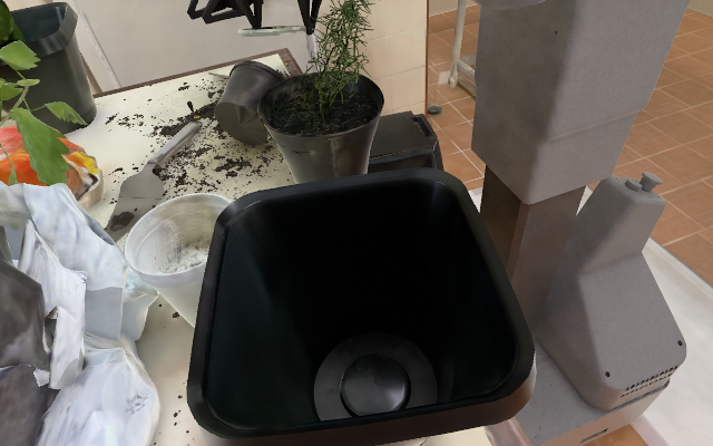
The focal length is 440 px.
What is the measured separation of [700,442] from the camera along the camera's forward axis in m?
1.111

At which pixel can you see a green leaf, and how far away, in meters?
(66, 112), 0.420 meters

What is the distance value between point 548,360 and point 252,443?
102.5 cm

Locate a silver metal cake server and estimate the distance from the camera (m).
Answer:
(142, 193), 0.557 m

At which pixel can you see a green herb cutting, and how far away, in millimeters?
(45, 155), 378 millimeters

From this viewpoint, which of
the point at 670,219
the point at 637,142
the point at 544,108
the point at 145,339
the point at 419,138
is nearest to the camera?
the point at 145,339

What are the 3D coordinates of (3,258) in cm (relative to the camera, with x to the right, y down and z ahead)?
(-22.4, 2.2, 27.9)

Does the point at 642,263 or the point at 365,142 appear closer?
the point at 365,142

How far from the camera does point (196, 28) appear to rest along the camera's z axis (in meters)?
1.344

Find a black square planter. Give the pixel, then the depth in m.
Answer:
(393, 285), 0.346 m

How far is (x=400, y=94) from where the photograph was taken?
174.6 centimetres

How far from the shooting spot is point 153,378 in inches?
15.00

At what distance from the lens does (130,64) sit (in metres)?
1.347

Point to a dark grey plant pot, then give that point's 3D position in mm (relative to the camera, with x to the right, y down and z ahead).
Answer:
[320, 115], at (-41, -121, 493)

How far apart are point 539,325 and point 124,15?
4.604 feet

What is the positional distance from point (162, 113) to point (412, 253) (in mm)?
561

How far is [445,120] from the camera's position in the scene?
2253 mm

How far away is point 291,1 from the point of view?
1.385 metres

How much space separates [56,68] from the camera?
1.994 feet

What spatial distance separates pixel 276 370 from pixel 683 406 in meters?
1.338

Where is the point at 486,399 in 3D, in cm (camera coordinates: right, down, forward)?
(5.6, 7.6, 18.9)
